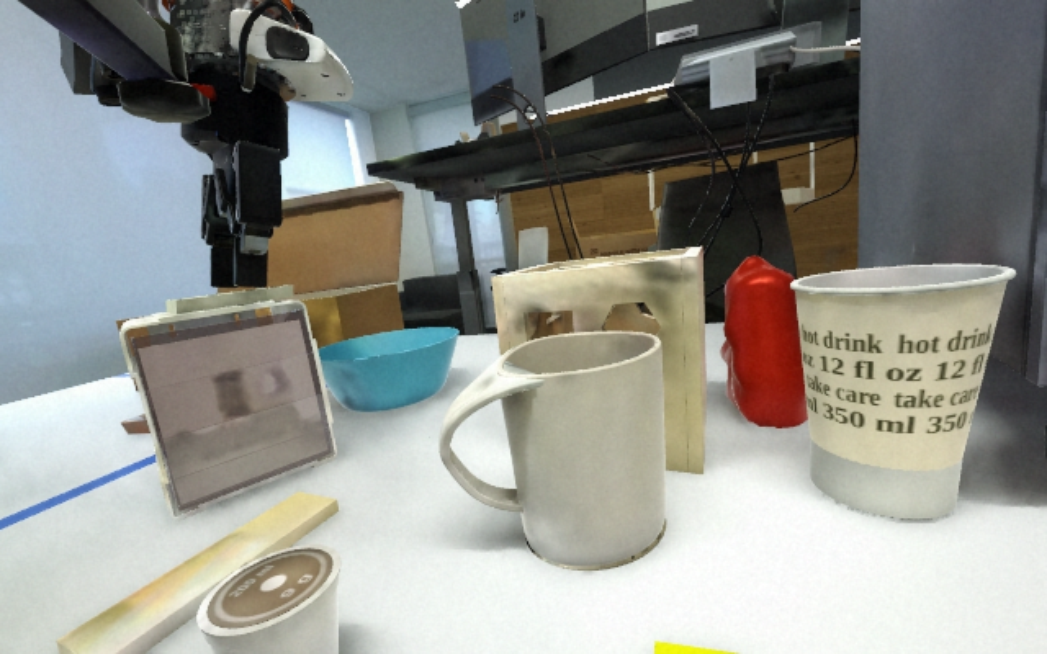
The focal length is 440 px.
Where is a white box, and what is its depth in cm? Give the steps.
Position in the image: (252, 406)
Edge pixels: (208, 309), (258, 485)
Size in pixels = sqrt((258 - 208)^2 + (485 - 309)^2) = 183 px
Physical size: about 13.8 cm
Distance = focal length * physical size / size in pixels = 440 * 13.8 / 183 = 33.2 cm
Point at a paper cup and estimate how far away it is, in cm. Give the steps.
Position in the image: (867, 453)
Edge pixels: (903, 266), (903, 518)
Size in pixels = 518 - 266 = 252 px
Physical size: about 13.9 cm
Distance = focal length * physical size / size in pixels = 440 * 13.9 / 252 = 24.3 cm
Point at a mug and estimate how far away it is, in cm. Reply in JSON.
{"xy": [615, 514], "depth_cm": 20.7}
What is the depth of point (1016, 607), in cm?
16.9
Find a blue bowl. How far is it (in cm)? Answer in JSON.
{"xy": [365, 362], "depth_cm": 44.9}
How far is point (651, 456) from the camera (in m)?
0.213
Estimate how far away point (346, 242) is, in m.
0.865
